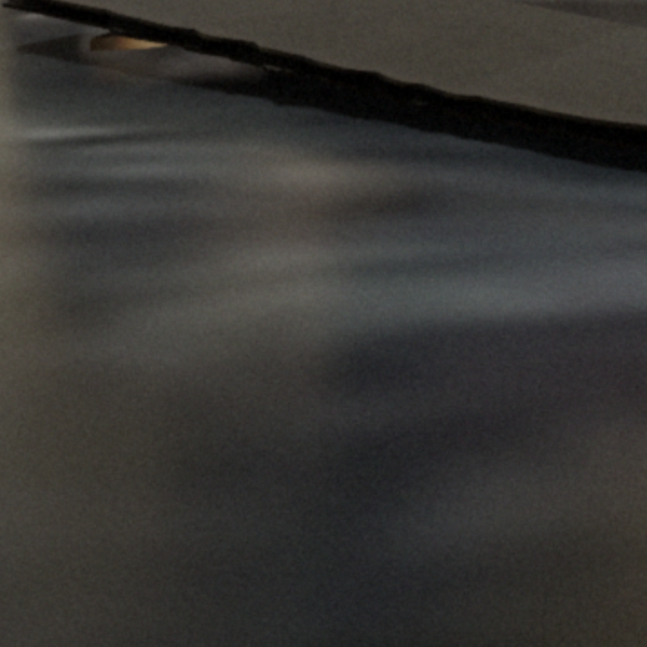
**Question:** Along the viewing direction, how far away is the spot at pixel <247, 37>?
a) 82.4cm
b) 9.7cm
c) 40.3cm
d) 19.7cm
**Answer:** d)

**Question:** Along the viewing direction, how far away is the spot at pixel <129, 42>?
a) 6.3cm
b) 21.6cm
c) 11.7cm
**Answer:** b)

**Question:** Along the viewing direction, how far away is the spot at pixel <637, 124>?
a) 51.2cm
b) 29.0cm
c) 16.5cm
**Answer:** c)

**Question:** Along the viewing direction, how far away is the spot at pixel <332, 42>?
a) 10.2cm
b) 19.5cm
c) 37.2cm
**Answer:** b)

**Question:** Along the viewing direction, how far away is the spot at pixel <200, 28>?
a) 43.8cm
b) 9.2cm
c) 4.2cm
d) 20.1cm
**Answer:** d)

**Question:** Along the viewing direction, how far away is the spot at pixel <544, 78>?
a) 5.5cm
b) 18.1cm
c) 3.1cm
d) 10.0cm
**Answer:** b)

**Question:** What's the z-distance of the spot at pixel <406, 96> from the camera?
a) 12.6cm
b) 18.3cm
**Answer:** b)

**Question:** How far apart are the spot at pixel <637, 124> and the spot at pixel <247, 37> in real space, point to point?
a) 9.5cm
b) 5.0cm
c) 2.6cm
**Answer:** b)

